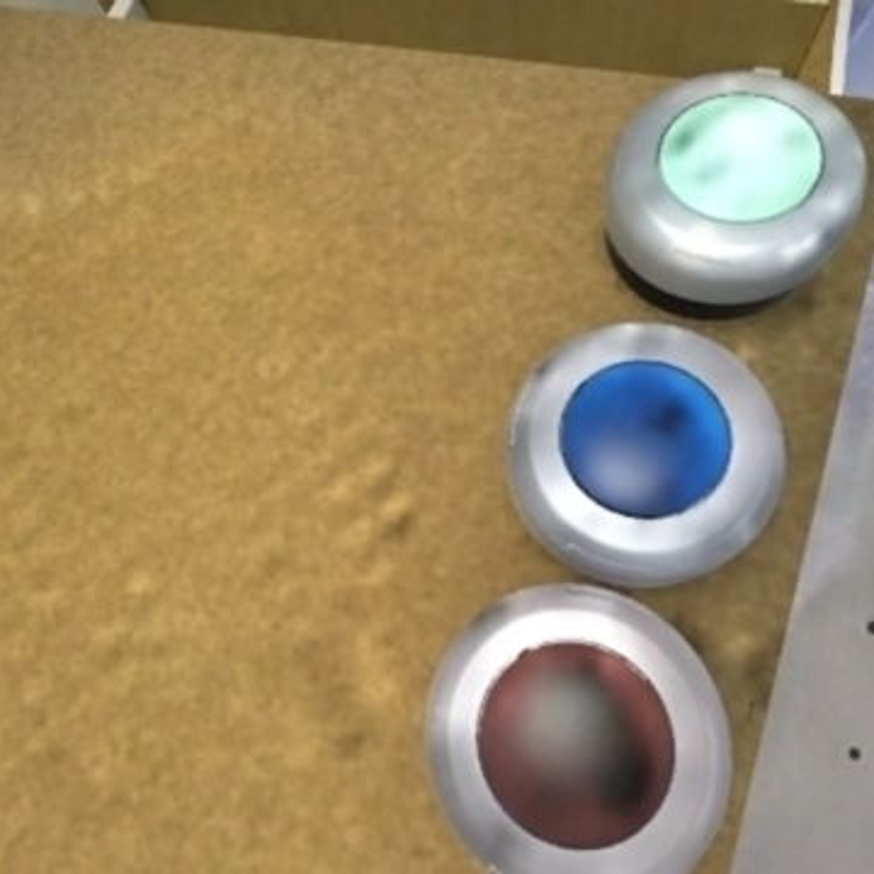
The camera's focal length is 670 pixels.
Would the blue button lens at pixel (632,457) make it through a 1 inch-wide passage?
no
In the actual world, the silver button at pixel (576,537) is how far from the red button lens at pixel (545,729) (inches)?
The real-world distance between the silver button at pixel (576,537) and the red button lens at pixel (545,729) is approximately 1.8 inches.
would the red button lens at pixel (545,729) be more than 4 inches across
no
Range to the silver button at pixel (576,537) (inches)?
The silver button at pixel (576,537) sits 6.7 inches from the camera.
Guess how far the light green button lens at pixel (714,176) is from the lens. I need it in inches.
The camera sees the light green button lens at pixel (714,176) at a depth of 7.5 inches.
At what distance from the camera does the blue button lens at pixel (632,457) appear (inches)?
The distance between the lens and the blue button lens at pixel (632,457) is 6.7 inches.
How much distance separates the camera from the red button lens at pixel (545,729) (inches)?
The red button lens at pixel (545,729) lies at roughly 6.1 inches from the camera.
